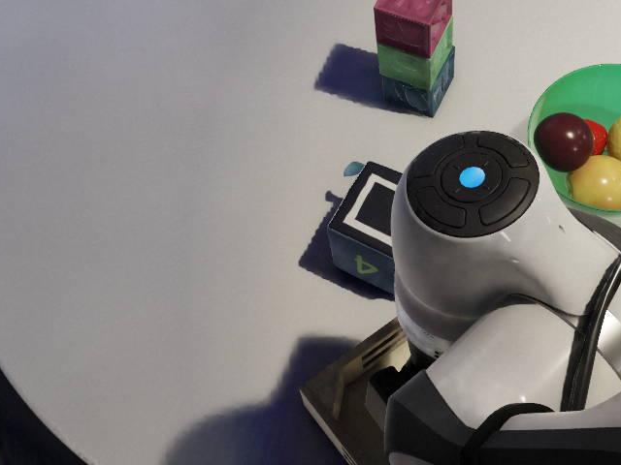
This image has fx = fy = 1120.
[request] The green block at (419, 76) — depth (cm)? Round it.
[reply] 106
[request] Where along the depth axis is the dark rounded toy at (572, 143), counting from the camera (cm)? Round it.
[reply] 99
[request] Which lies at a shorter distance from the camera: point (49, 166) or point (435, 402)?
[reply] point (435, 402)
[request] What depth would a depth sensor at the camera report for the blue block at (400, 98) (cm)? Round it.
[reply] 112
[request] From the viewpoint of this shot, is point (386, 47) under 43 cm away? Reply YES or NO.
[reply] NO
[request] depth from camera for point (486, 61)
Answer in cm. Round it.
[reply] 114
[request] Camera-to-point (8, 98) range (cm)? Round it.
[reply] 118
